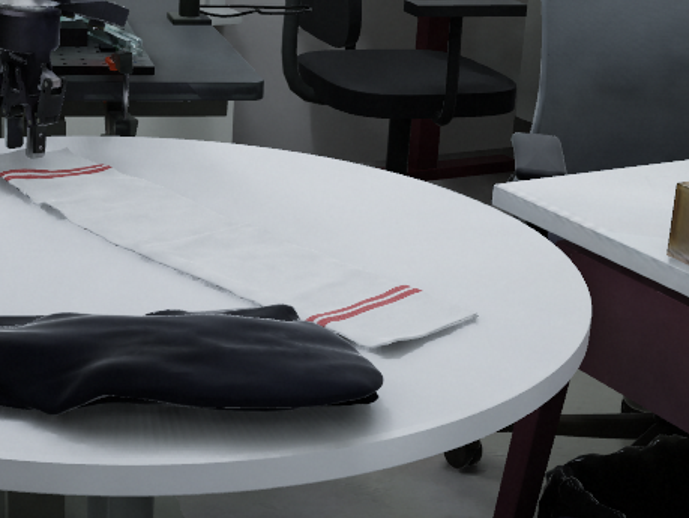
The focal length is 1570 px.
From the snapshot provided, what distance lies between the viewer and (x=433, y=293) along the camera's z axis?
4.957 feet

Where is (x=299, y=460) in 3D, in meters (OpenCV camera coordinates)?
(-0.033, 0.149, 1.166)

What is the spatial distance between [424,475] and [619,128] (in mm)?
700

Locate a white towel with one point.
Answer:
(234, 252)

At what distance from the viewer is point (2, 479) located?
44.49 inches

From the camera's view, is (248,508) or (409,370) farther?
(248,508)

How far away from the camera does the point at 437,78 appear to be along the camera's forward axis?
143.61 inches

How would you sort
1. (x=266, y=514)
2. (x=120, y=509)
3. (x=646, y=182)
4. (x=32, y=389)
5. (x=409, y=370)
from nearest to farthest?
(x=32, y=389) < (x=409, y=370) < (x=120, y=509) < (x=646, y=182) < (x=266, y=514)

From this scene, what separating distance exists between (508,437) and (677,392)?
1.306 m

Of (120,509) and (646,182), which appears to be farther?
(646,182)

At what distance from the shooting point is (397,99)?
3468 millimetres

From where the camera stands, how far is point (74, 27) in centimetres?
212.4

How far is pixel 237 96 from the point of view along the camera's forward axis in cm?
204.4

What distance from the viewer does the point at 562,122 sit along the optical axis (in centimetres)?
248.1

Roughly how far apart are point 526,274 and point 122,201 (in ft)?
1.469

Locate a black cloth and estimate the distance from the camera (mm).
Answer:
(263,353), 1228 mm

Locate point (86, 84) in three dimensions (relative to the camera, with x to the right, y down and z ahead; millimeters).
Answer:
(-327, -221, 1989)

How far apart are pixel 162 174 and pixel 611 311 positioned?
537mm

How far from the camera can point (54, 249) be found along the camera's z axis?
155.6 centimetres
